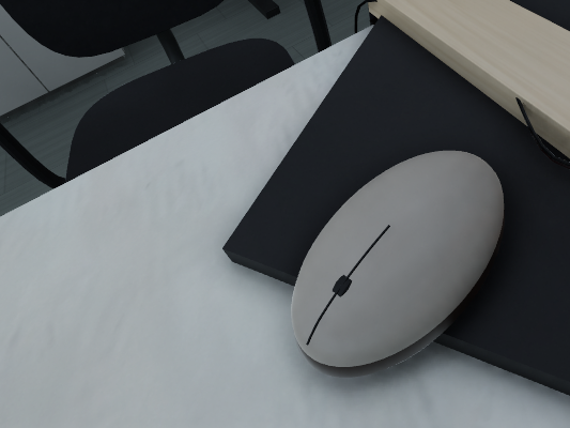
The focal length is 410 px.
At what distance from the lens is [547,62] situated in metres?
0.206

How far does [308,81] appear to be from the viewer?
0.976ft

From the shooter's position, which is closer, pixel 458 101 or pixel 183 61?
pixel 458 101

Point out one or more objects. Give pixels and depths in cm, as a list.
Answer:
- mouse (419,243): 14.8 cm

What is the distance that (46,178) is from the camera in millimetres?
815

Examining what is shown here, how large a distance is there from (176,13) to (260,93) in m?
0.642

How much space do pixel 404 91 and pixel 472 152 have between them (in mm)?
62

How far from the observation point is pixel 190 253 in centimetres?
23.3

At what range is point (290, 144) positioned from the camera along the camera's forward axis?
0.263 metres

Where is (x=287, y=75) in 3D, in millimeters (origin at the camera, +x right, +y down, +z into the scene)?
(2, -104, 310)

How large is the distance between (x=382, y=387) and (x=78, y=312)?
0.166m

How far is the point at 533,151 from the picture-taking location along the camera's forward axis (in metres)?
0.193

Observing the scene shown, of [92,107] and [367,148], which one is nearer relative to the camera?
[367,148]

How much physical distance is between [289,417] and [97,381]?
0.097 metres

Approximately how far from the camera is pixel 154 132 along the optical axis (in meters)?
0.794

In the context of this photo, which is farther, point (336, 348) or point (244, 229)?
point (244, 229)

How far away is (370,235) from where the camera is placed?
0.154m

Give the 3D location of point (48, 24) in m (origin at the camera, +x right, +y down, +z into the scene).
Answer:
(-0.449, -0.361, 0.803)
